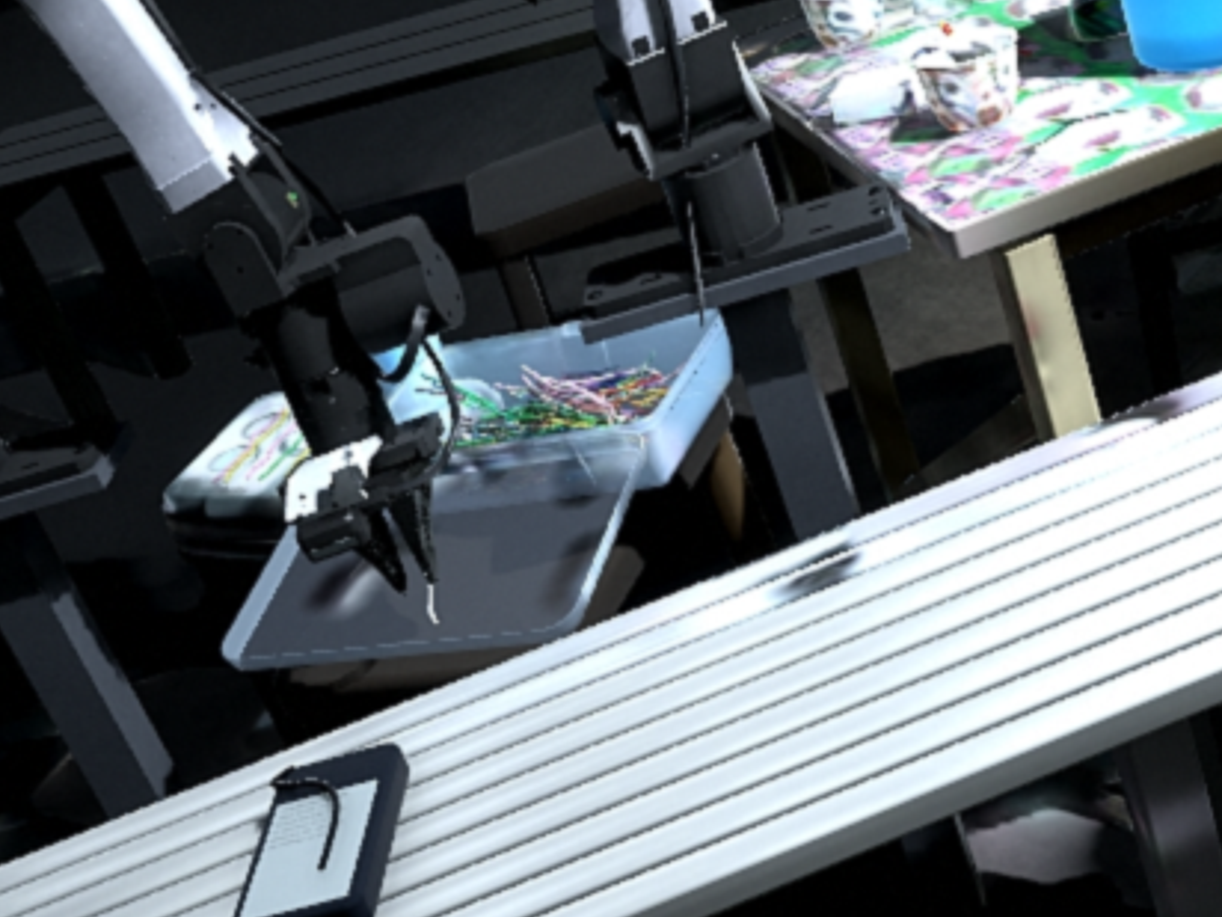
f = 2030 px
Operator: Kindly provide the distance between the dark rectangular slab seen at 301,894 and the patterned cup seen at 837,13.
[A] 1.1 feet
[B] 4.4 feet
[C] 2.8 feet
[D] 1.8 feet
Robot: C
Operator: open gripper how much for the patterned container seen at 983,57? Measure in feet.
Robot: 0.2 feet
Operator: How far off is the dark rectangular slab from whoever took this picture?
[A] 5.9 feet
[B] 3.4 feet
Robot: B
Operator: Tell me the distance from the viewpoint to the patterned cup seen at 837,13.
[A] 23.1 feet
[B] 49.0 feet
[C] 10.9 feet
[D] 5.1 feet
Robot: D
